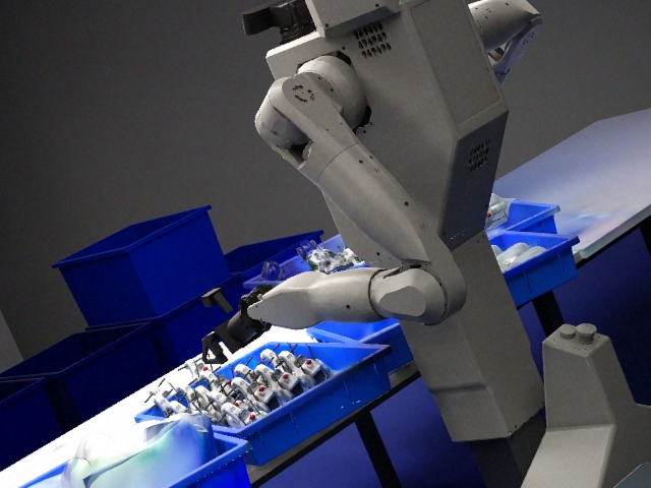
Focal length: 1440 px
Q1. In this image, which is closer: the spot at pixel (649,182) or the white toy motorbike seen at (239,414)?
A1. The white toy motorbike seen at (239,414).

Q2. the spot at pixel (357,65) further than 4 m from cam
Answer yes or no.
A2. No.

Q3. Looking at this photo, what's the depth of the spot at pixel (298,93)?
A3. 2.66 m.

